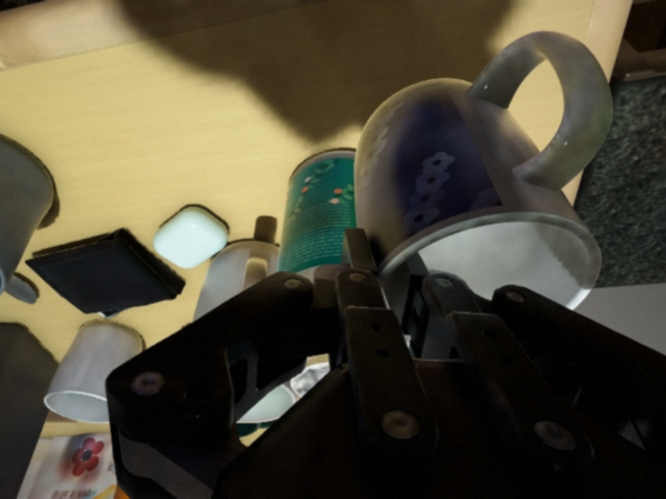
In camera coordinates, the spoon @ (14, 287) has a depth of 42.3 cm.
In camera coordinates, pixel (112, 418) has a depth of 8.0 cm.
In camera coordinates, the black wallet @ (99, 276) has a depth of 38.4 cm.
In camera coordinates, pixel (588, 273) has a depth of 15.2 cm.
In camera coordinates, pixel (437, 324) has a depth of 11.5 cm.
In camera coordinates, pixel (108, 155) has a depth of 31.1 cm.
